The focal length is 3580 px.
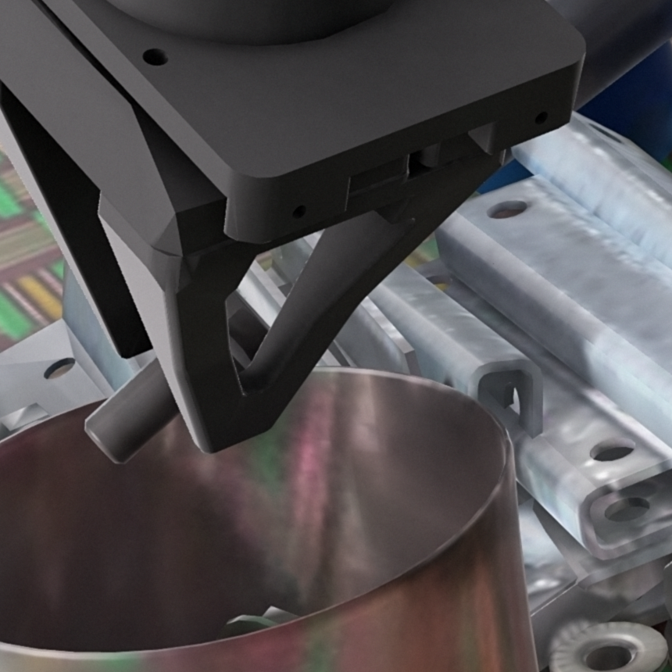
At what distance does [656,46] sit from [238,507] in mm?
327

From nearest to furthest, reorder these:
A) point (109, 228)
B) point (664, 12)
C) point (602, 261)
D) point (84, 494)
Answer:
1. point (109, 228)
2. point (84, 494)
3. point (602, 261)
4. point (664, 12)

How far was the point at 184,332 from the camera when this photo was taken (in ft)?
1.869

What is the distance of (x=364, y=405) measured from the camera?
674 mm

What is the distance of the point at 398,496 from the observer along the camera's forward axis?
0.679 metres

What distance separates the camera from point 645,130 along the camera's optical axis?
39.55 inches

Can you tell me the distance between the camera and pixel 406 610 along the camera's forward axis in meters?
0.594

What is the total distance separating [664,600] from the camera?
2.713 feet

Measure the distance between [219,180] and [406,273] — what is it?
383mm

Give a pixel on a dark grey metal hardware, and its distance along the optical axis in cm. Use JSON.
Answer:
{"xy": [131, 409], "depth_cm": 62.0}

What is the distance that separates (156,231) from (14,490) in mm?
140

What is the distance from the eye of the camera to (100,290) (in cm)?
61.7

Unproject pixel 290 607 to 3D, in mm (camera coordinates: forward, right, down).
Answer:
(701, -9, 53)

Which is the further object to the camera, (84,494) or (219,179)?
(84,494)

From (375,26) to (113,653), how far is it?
11.4 cm

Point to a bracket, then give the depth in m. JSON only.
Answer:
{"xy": [636, 347], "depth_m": 0.826}

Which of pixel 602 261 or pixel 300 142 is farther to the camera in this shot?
pixel 602 261

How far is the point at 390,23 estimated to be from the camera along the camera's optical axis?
547 mm

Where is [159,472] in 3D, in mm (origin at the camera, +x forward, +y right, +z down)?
(687, -34, 26)
